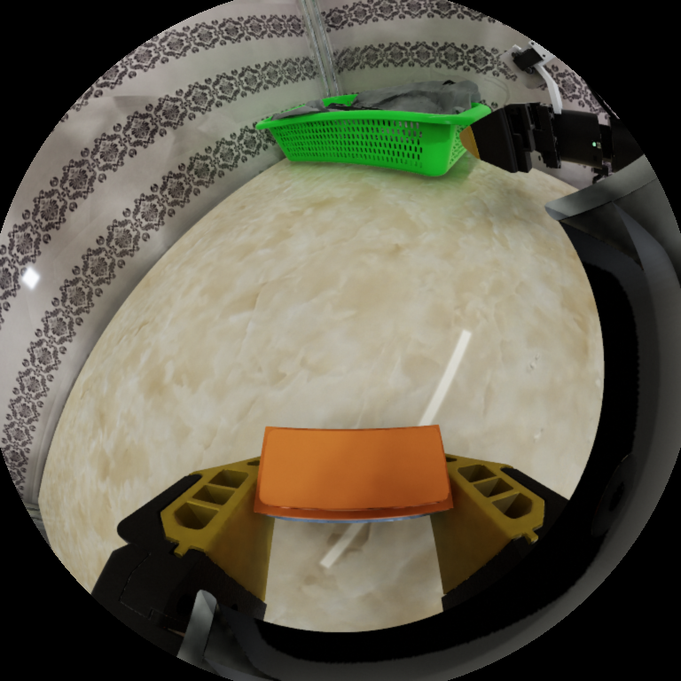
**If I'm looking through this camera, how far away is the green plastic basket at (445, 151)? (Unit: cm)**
22.8 centimeters

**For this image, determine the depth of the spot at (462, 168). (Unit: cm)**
28.5 centimeters

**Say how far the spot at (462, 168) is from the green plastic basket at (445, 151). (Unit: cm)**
8.5 centimeters

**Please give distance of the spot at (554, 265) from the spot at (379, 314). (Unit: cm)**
19.7 centimeters

